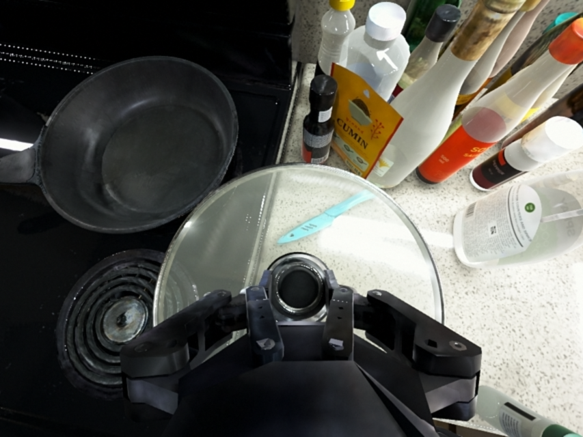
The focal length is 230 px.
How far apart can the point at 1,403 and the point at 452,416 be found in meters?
0.491

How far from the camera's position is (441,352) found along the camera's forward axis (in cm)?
8.2

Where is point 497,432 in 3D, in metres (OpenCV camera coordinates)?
(0.285, 0.296, 0.307)

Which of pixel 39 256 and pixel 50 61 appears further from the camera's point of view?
pixel 50 61

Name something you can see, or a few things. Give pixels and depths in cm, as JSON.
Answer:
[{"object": "sauce bottle", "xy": [488, 129], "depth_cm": 27.3}, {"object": "pan", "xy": [175, 111], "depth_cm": 38.3}, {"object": "frosted glass bottle", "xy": [465, 49], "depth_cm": 20.0}]

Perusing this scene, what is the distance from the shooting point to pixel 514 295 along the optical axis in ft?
1.165

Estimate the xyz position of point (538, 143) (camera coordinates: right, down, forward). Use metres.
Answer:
(0.328, -0.100, 0.293)

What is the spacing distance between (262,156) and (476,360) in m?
0.359

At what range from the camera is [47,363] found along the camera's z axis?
30.2cm

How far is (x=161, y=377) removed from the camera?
0.086 metres

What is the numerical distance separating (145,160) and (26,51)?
14.64 inches

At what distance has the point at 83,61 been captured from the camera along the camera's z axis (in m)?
0.440

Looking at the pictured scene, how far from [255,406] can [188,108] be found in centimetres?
43.5

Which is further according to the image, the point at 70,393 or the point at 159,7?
the point at 159,7

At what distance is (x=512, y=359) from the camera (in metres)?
0.330

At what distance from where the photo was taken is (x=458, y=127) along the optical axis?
30.5 cm

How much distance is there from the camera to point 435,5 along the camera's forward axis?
0.319 metres

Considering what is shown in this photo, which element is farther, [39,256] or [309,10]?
[309,10]
